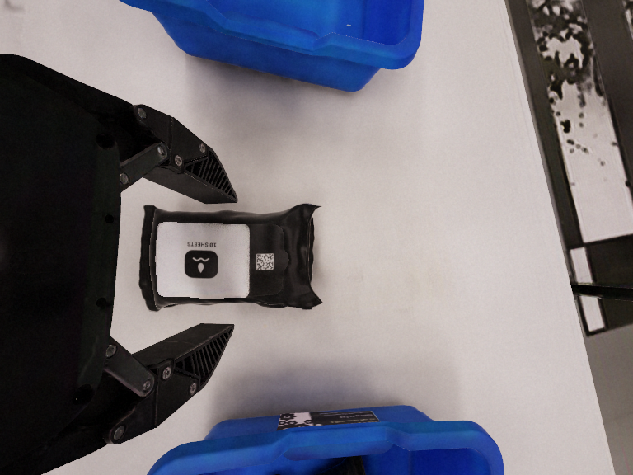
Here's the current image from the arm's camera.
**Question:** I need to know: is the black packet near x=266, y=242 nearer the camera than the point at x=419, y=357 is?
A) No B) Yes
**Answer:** B)

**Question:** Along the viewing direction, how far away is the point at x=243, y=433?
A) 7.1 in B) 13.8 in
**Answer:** A)

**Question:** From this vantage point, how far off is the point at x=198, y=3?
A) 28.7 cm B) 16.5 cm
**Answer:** B)

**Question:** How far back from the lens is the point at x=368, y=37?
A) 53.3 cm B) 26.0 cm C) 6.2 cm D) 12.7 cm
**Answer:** B)

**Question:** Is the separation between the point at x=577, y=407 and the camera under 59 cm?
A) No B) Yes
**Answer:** B)

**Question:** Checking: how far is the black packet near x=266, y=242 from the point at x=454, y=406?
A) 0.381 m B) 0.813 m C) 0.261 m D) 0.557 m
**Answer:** C)

